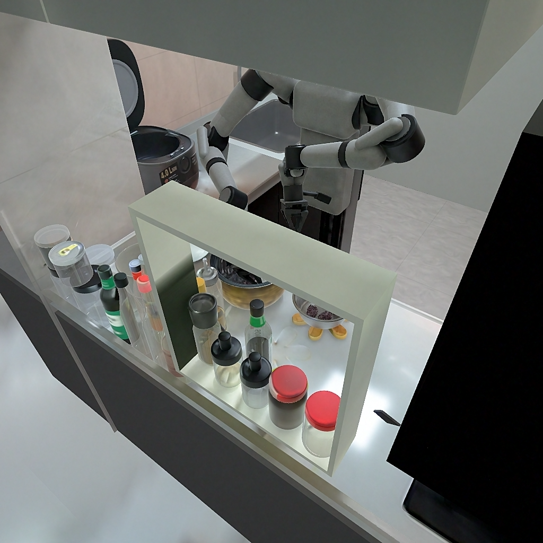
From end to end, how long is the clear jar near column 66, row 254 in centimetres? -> 12.0 cm
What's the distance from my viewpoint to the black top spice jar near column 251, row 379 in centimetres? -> 78.4 cm
